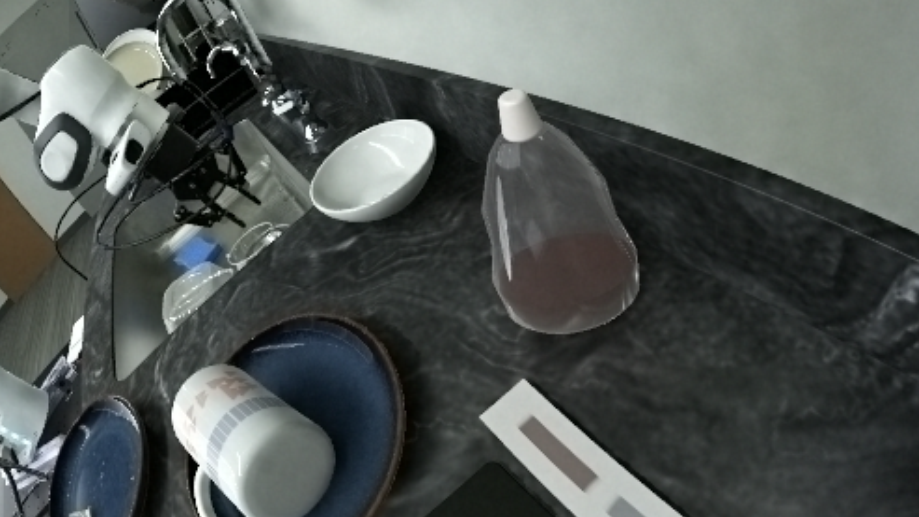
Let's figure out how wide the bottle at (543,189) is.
7.4 centimeters
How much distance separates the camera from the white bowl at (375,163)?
51.3 centimeters
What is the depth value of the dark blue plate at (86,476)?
29.0 centimeters
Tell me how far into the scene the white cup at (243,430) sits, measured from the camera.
22.0 centimeters
